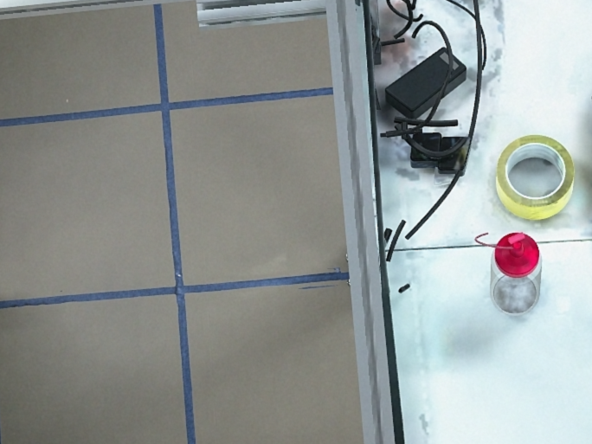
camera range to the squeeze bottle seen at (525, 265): 4.25 m.
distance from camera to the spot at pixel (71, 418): 4.31 m.
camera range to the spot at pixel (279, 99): 4.43 m.
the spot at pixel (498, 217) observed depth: 4.45 m.
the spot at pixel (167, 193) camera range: 4.40 m.
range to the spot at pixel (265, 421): 4.29 m.
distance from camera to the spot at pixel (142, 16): 4.47 m.
